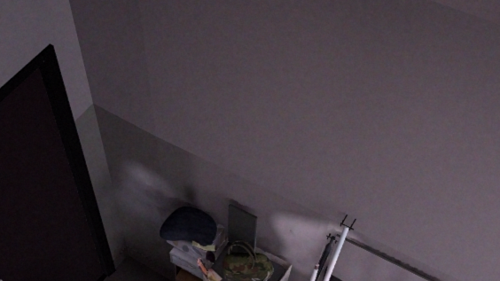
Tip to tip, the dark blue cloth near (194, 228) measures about 0.28 meters.
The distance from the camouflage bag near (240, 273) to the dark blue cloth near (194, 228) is 0.36 meters.
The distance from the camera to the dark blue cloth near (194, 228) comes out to 3.56 meters.
